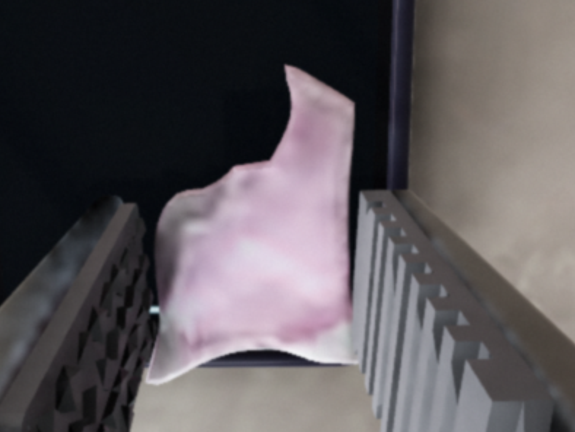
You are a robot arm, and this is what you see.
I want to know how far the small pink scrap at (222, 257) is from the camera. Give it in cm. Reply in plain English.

The small pink scrap at (222, 257) sits about 6.9 centimeters away.

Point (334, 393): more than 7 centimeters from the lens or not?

yep

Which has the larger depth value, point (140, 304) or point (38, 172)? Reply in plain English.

Farther: point (38, 172)

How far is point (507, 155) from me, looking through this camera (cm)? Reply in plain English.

Roughly 10.4 centimeters.

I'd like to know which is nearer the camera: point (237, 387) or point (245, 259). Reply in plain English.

Point (245, 259) sits closer.

